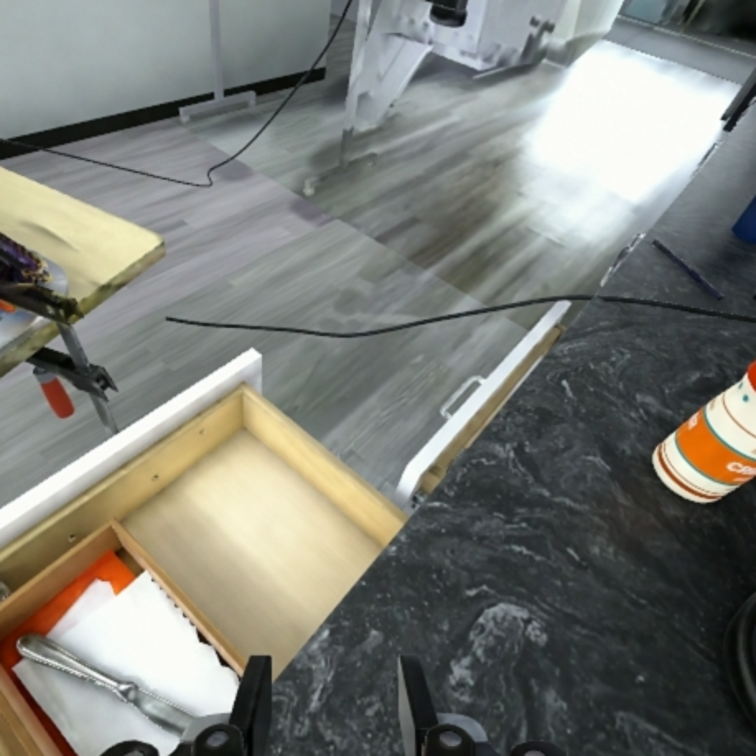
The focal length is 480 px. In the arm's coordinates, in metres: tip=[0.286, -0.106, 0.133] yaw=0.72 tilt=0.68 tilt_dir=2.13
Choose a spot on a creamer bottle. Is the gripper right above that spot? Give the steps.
Creamer bottle: at (727, 448)
Where the gripper would land: (296, 735)
Offset right in the picture ≈ 0.366 m
Offset up in the picture ≈ 0.205 m
Picture right, in the arm's axes = (cos(yaw), sin(yaw)) = (cos(0.72), sin(0.72)) = (0.752, 0.659)
Picture up, in the arm's axes = (-sin(yaw), cos(yaw)) = (-0.659, 0.752)
Move = offset right × picture right + offset up × picture up = 0.366 × (0.752, 0.659) + 0.205 × (-0.659, 0.752) = (0.140, 0.395) m
New position = tip + move = (0.286, -0.106) + (0.140, 0.395) = (0.426, 0.289) m
Length of the move = √(0.140² + 0.395²) = 0.419 m
Lined up (within 0.02 m)? 0.419 ≥ 0.02, so no
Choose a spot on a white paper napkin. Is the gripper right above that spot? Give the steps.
White paper napkin: at (140, 636)
Where the gripper would land: (296, 735)
Offset right in the picture ≈ -0.148 m
Offset up in the picture ≈ 0.085 m
Picture right, in the arm's axes = (cos(yaw), sin(yaw)) = (cos(0.72), sin(0.72)) = (0.752, 0.659)
Picture up, in the arm's axes = (-sin(yaw), cos(yaw)) = (-0.659, 0.752)
Move = offset right × picture right + offset up × picture up = -0.148 × (0.752, 0.659) + 0.085 × (-0.659, 0.752) = (-0.167, -0.034) m
New position = tip + move = (0.286, -0.106) + (-0.167, -0.034) = (0.119, -0.140) m
Length of the move = √((-0.167)² + (-0.034)²) = 0.170 m
Lined up (within 0.02 m)? 0.170 ≥ 0.02, so no
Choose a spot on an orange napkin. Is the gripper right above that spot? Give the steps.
Orange napkin: at (104, 574)
Where the gripper would land: (296, 735)
Offset right in the picture ≈ -0.200 m
Offset up in the picture ≈ 0.142 m
Picture right, in the arm's axes = (cos(yaw), sin(yaw)) = (cos(0.72), sin(0.72)) = (0.752, 0.659)
Picture up, in the arm's axes = (-sin(yaw), cos(yaw)) = (-0.659, 0.752)
Move = offset right × picture right + offset up × picture up = -0.200 × (0.752, 0.659) + 0.142 × (-0.659, 0.752) = (-0.244, -0.025) m
New position = tip + move = (0.286, -0.106) + (-0.244, -0.025) = (0.042, -0.131) m
Length of the move = √((-0.244)² + (-0.025)²) = 0.245 m
Lined up (within 0.02 m)? 0.245 ≥ 0.02, so no
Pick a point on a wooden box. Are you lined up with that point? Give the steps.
Wooden box: at (32, 740)
Where the gripper would land: (296, 735)
Offset right in the picture ≈ -0.198 m
Offset up in the picture ≈ 0.001 m
Picture right, in the arm's axes = (cos(yaw), sin(yaw)) = (cos(0.72), sin(0.72)) = (0.752, 0.659)
Picture up, in the arm's axes = (-sin(yaw), cos(yaw)) = (-0.659, 0.752)
Move = offset right × picture right + offset up × picture up = -0.198 × (0.752, 0.659) + 0.001 × (-0.659, 0.752) = (-0.150, -0.130) m
New position = tip + move = (0.286, -0.106) + (-0.150, -0.130) = (0.136, -0.236) m
Length of the move = √((-0.150)² + (-0.130)²) = 0.198 m
Lined up (within 0.02 m)? 0.198 ≥ 0.02, so no
